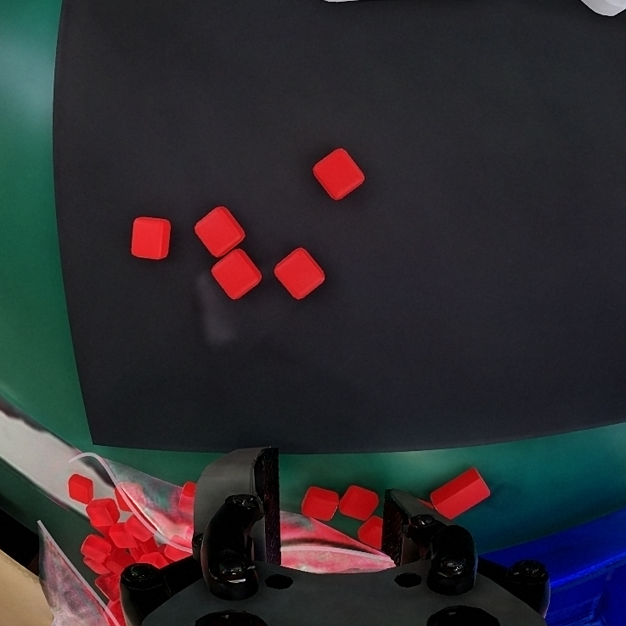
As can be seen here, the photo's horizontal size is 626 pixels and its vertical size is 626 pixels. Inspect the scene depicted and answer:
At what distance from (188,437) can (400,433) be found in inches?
2.98

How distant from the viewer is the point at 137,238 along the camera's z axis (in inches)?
4.70

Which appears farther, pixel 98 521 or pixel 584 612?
pixel 584 612

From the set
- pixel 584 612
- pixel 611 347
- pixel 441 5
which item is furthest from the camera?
pixel 584 612

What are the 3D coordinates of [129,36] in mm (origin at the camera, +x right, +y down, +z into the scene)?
(-63, -92, 110)

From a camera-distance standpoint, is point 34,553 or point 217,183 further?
point 34,553

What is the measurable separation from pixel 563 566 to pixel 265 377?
0.141 metres

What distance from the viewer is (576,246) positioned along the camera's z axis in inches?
4.90

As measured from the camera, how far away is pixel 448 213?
0.123m

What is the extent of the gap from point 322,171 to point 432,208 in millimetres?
37

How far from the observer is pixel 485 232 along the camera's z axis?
0.124m

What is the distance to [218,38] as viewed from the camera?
0.363ft

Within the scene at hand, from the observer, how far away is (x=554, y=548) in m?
0.144

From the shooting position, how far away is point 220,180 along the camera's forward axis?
0.400ft

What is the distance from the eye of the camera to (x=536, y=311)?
130 millimetres

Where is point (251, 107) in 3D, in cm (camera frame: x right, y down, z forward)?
(-1.9, -6.3, 11.6)

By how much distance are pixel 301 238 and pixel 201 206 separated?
33 millimetres
